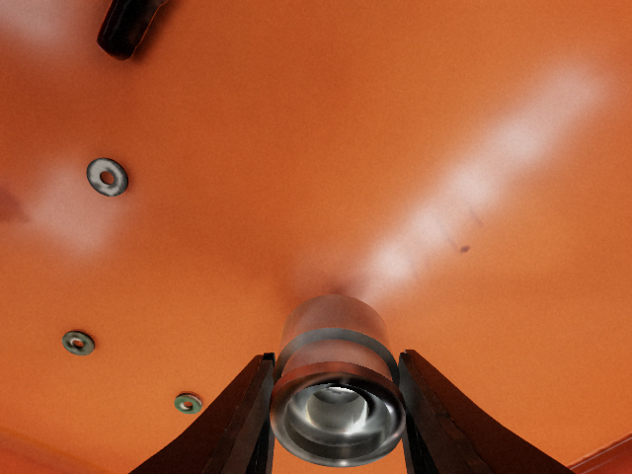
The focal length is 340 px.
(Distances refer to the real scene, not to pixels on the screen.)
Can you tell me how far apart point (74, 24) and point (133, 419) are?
0.14m

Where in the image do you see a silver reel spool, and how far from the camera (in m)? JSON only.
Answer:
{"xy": [330, 350], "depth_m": 0.079}

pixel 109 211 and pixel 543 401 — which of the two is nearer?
pixel 109 211

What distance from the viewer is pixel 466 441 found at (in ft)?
0.17

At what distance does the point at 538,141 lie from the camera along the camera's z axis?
95 mm

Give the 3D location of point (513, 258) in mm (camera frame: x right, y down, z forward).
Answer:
(64, 7, 111)

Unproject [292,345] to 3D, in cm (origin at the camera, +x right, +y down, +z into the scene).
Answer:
(-0.6, 2.7, 8.4)

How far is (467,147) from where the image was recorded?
0.10 metres

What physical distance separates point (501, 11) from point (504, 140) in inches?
1.23

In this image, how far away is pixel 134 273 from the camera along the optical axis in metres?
0.12

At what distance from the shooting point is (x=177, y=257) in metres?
0.11

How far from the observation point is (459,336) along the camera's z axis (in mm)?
125

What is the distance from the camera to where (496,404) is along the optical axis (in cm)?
14.1

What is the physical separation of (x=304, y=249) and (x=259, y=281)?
0.02 metres

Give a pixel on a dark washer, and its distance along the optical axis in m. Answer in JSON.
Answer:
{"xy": [88, 341], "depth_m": 0.126}

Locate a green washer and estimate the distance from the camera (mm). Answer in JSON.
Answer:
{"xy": [183, 407], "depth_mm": 140}

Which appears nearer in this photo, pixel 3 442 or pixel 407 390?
pixel 407 390

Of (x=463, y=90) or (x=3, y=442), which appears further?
(x=3, y=442)

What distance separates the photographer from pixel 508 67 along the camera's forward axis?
87mm

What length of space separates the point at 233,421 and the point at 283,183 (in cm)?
6.3

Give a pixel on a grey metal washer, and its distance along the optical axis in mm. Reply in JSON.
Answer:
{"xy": [102, 166], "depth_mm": 98}
